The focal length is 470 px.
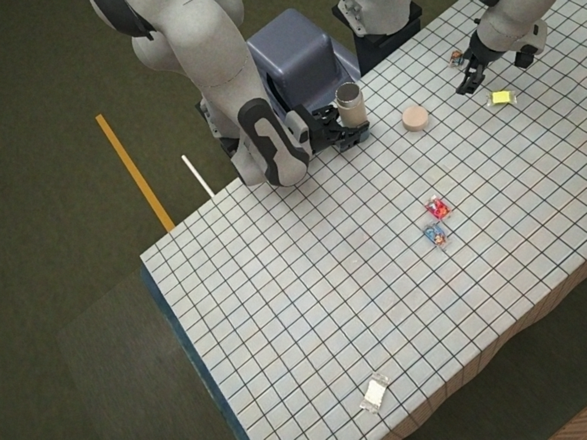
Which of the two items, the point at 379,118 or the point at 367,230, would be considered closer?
the point at 367,230

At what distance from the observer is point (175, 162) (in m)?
2.277

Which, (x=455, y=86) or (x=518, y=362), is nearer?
(x=455, y=86)

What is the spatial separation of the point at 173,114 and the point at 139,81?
0.358m

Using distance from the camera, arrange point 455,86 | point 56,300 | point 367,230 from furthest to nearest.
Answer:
point 56,300, point 455,86, point 367,230

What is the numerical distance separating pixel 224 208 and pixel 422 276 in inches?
20.74

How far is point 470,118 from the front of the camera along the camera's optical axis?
115.0cm

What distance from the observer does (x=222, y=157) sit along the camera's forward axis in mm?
2216

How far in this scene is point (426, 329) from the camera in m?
0.972

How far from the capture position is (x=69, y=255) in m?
2.207

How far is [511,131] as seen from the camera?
1107 mm

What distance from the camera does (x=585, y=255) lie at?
95.3 centimetres

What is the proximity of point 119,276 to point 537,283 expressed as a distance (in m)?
1.704

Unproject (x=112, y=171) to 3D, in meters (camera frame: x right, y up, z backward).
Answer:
(-0.907, 0.243, -2.357)

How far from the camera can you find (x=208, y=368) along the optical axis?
1057 millimetres

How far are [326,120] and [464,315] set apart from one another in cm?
53.9

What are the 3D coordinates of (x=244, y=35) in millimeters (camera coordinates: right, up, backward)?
(-260, 990, -2520)
